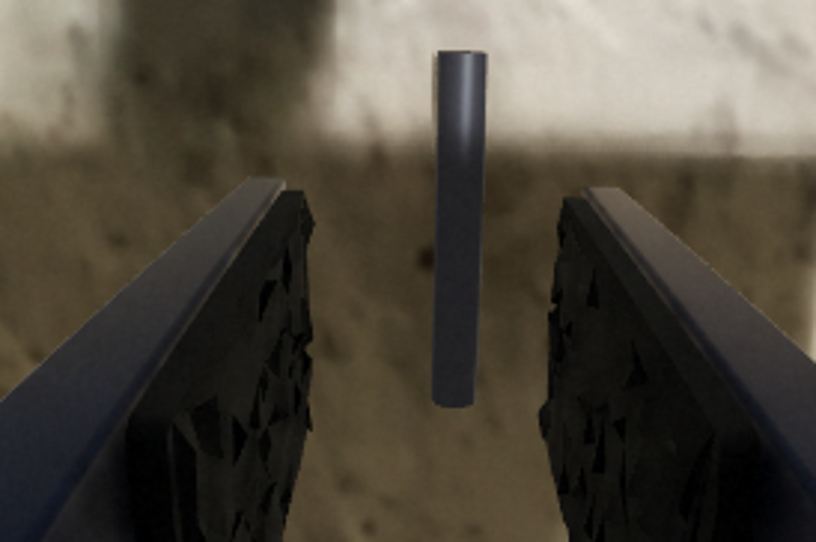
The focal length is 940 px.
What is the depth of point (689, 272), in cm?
6.1
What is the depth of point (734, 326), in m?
0.051
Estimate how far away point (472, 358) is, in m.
0.119
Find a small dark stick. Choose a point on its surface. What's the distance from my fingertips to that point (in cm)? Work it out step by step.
Where the fingertips would meet: pixel (430, 318), depth ≈ 9.1 cm
Small dark stick: pixel (460, 245), depth ≈ 11.4 cm
Ahead = object depth − fingertip depth = 11.4 − 9.1 = 2.3 cm
Right of the fingertips ≈ 0.5 cm
Down from the fingertips ≈ -0.8 cm
Distance = √(ahead² + right² + down²) = √(2.3² + 0.5² + (-0.8)²) = 2.5 cm
